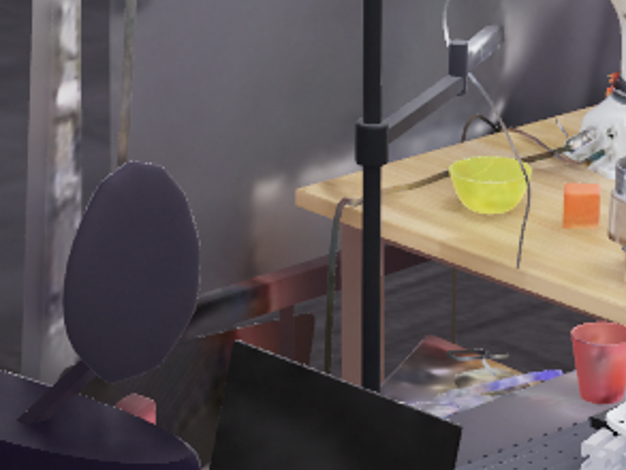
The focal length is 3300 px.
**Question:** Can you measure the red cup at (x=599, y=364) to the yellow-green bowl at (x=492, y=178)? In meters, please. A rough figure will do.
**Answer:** 0.8 m

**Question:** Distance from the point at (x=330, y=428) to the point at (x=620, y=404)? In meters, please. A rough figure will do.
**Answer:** 0.5 m

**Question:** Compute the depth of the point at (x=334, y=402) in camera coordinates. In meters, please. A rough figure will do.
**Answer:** 3.6 m

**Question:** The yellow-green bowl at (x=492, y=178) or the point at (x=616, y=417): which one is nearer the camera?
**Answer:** The point at (x=616, y=417)

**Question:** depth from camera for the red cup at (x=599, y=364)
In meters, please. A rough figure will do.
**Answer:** 4.1 m

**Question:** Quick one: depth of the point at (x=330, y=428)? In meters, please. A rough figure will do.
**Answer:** 3.6 m

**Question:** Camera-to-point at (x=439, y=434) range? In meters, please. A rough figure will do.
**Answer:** 3.5 m

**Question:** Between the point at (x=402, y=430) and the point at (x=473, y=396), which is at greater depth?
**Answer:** The point at (x=473, y=396)

